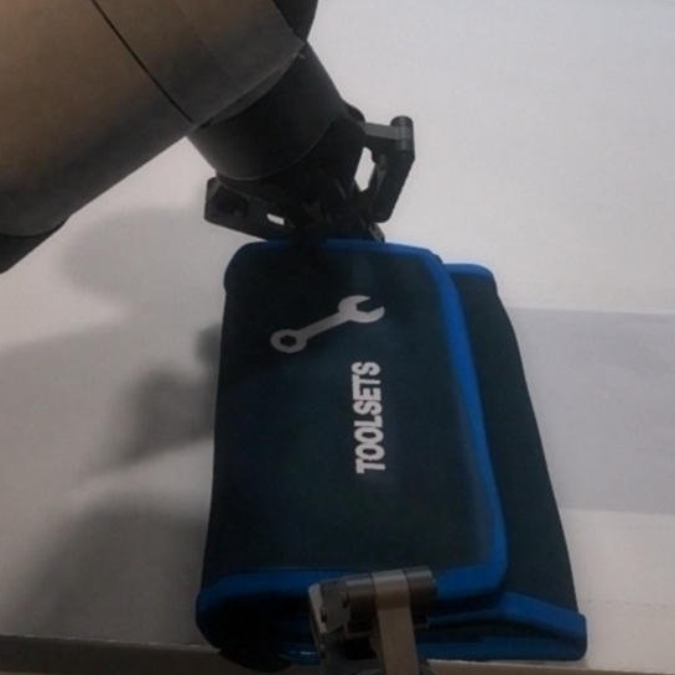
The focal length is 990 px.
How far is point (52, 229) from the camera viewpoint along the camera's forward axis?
35.0 cm

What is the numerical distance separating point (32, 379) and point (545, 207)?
1.162 feet

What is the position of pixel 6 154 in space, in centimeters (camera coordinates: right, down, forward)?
(-10.1, -5.6, 30.4)

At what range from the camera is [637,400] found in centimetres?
52.2

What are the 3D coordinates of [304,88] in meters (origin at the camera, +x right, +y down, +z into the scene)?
(-0.015, -0.115, 0.458)

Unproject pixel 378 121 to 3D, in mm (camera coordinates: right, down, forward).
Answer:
(32, -167, 765)

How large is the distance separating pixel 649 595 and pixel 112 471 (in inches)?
9.80

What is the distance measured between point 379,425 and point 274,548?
7.9 centimetres

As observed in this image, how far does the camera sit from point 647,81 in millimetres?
840

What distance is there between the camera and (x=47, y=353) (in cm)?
53.8

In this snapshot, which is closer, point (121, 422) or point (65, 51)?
point (65, 51)

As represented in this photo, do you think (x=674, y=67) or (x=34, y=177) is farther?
(x=674, y=67)

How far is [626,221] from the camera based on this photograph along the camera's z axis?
0.66 meters

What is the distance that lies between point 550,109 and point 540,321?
0.28 metres

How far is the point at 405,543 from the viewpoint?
395mm

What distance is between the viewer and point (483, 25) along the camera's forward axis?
92.8 centimetres

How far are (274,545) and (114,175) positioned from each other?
15.5 centimetres

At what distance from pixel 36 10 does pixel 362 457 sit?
0.22 m

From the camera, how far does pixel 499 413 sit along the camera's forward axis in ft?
1.55

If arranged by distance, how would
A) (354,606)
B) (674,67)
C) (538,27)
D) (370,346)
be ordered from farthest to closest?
(538,27), (674,67), (370,346), (354,606)

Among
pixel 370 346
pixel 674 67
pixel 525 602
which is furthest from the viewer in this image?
pixel 674 67

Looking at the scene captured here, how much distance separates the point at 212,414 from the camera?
50.5 centimetres

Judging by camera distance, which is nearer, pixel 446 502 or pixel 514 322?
pixel 446 502
